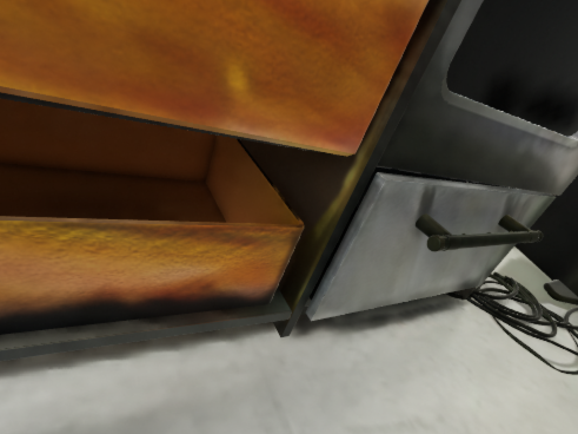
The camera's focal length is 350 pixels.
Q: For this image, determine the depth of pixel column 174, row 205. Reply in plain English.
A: That's 419 millimetres.
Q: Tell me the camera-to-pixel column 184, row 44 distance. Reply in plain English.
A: Estimated at 168 millimetres.
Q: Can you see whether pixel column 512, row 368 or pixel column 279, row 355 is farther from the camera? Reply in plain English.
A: Pixel column 512, row 368 is farther.
